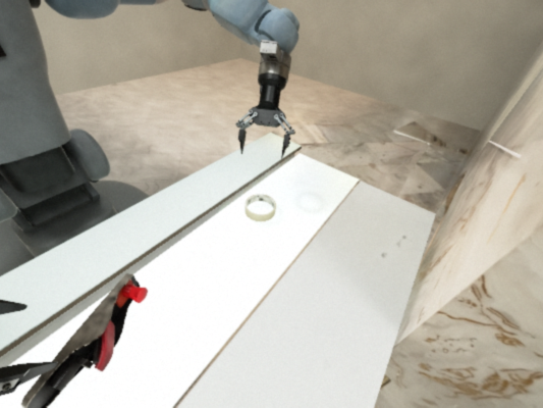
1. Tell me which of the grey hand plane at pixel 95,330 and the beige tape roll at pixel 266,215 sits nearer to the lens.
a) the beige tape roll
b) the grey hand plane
b
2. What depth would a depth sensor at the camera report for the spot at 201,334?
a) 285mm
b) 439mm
b
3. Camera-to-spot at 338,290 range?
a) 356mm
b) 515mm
b
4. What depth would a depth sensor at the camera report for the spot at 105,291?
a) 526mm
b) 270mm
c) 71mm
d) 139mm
a
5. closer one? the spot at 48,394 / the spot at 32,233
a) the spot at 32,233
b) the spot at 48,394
b
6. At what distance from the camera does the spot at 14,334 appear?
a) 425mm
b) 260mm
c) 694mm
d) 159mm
a
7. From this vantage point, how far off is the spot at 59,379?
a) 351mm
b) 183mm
a
